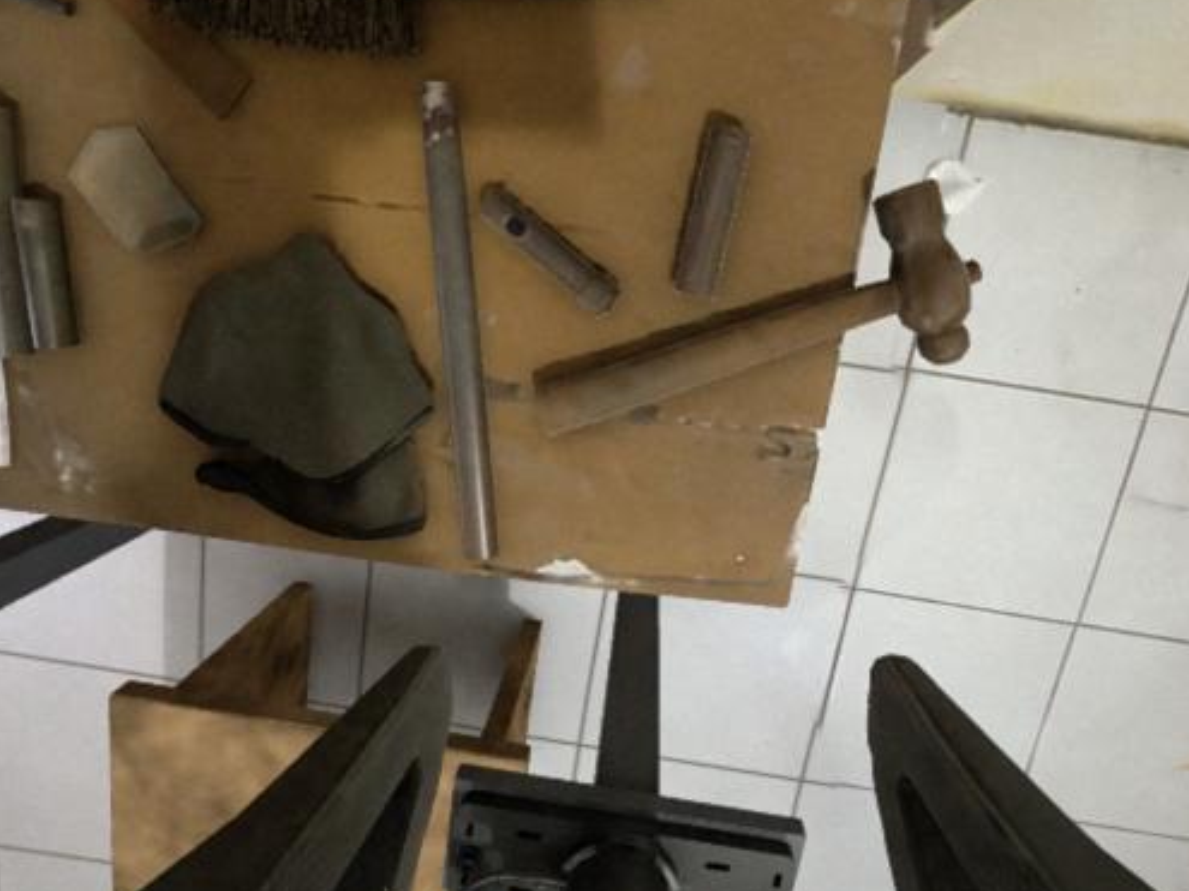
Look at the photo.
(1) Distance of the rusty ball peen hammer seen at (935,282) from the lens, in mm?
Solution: Estimated at 267 mm.
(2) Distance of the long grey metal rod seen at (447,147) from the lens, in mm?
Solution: Estimated at 284 mm.
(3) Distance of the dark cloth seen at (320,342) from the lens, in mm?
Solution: Estimated at 288 mm.
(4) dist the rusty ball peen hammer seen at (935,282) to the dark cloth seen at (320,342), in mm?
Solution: approx 281 mm
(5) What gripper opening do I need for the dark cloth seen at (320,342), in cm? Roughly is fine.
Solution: roughly 11 cm
